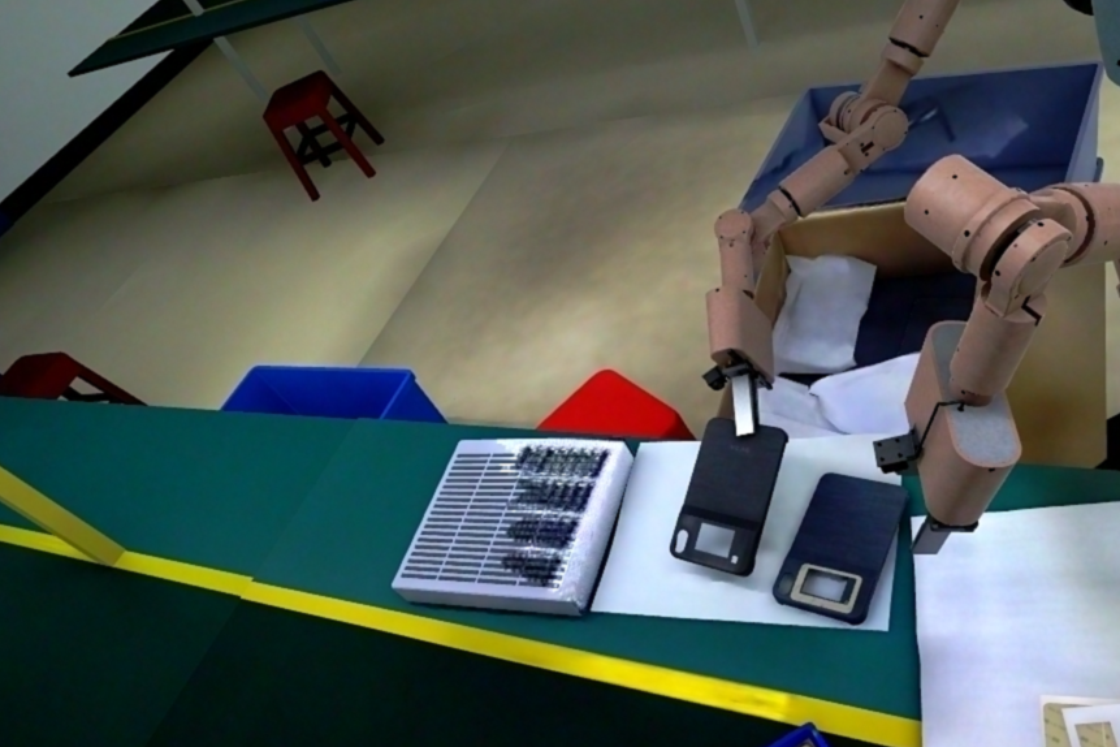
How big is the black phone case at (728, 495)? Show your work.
True size ≈ 18.2 cm
Edges: (709, 567), (745, 436)
Size in pixels = √((745 - 709)² + (567 - 436)²) = 136 px
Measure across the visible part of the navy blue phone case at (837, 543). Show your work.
True size ≈ 12.1 cm
Edges: (798, 530), (885, 560)
Size in pixels = √((885 - 798)² + (560 - 530)²) = 92 px
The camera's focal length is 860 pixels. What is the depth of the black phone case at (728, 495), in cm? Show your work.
Depth = focal length · true size / size in pixels = 860 · 18.2 / 136 = 115.1 cm
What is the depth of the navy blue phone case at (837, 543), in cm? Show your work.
Depth = focal length · true size / size in pixels = 860 · 12.1 / 92 = 113.1 cm
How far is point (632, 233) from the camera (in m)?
3.050
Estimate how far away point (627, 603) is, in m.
1.182
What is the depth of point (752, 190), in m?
2.042
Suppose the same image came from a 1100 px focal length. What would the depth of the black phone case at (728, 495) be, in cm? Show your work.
Depth = focal length · true size / size in pixels = 1100 · 18.2 / 136 = 147.2 cm
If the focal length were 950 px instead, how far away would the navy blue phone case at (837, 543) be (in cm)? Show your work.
Depth = focal length · true size / size in pixels = 950 · 12.1 / 92 = 124.9 cm
